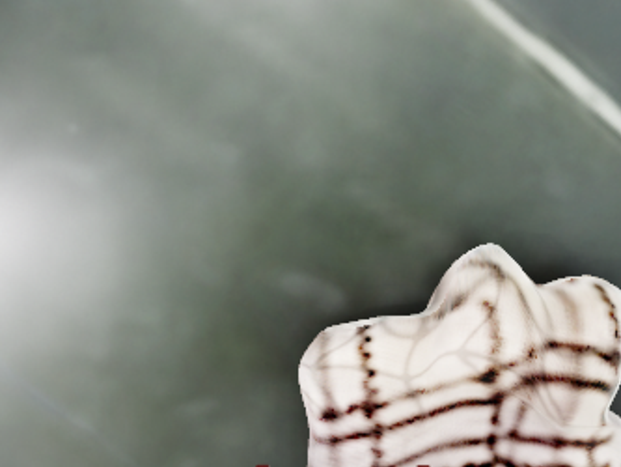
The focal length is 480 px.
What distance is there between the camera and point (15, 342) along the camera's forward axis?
17.9 cm

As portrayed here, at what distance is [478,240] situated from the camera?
15.9 centimetres

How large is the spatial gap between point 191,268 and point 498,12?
0.131 metres

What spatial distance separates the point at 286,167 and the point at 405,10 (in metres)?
0.063

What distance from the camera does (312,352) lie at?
0.497ft

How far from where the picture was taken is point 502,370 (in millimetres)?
134

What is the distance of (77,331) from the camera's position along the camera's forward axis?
17.6cm

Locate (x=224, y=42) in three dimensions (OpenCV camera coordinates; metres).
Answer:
(-0.027, -0.062, 0.155)

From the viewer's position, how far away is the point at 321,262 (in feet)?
0.541

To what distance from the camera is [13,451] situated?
0.610 feet

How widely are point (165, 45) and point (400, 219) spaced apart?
0.312 ft

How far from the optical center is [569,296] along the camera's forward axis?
0.454 feet

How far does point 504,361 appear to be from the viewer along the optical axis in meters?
0.133

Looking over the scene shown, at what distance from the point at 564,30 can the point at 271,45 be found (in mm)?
94

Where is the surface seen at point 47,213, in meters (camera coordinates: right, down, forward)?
(-0.087, -0.008, 0.170)

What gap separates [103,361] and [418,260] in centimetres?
11.4

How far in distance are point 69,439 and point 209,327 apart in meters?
0.065

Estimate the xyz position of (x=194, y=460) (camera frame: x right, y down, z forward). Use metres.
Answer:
(-0.040, 0.080, 0.181)
